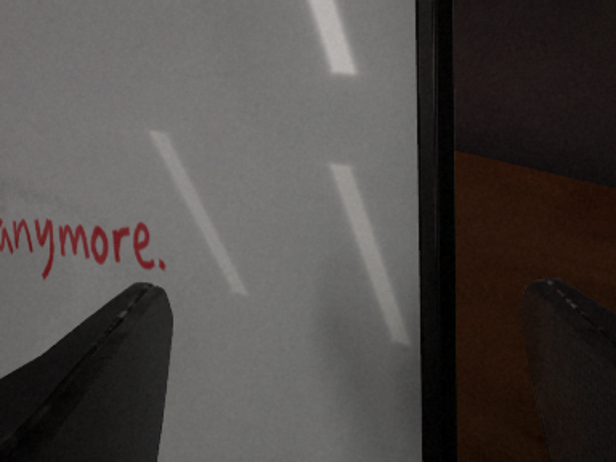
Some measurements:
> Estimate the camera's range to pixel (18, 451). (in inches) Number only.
3.4
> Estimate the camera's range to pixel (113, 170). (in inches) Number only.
9.2
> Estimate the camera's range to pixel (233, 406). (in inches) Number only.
8.2
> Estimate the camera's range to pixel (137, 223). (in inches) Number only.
9.0
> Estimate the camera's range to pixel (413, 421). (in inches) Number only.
6.6
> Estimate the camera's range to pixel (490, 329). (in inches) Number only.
11.6
